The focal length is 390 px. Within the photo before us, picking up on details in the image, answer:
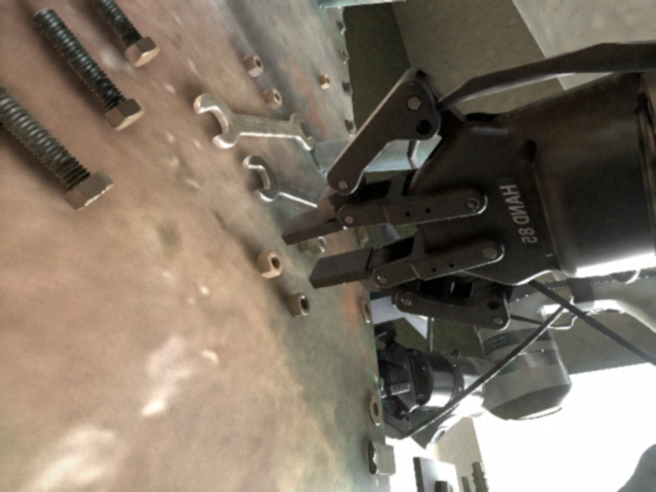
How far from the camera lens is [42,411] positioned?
0.370 ft

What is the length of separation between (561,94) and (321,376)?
207mm

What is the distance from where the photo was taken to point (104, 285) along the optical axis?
14.1 centimetres

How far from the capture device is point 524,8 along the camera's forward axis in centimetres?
53.6

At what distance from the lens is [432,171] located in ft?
0.535

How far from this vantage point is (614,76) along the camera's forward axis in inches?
5.31

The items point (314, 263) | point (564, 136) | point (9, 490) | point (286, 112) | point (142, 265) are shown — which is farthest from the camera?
point (286, 112)

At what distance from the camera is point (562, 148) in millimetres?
129

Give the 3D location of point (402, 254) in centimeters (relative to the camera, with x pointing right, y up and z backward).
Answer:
(4.2, -0.5, -21.7)

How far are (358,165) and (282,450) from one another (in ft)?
0.496

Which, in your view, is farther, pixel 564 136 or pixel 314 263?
pixel 314 263

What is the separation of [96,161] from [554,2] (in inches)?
21.16

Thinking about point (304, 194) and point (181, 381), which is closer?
point (181, 381)

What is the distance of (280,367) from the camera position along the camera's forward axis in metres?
0.223

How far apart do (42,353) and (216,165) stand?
0.137 metres

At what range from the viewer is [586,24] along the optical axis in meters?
0.407

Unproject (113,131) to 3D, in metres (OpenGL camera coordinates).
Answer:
(-0.092, 0.049, -0.166)
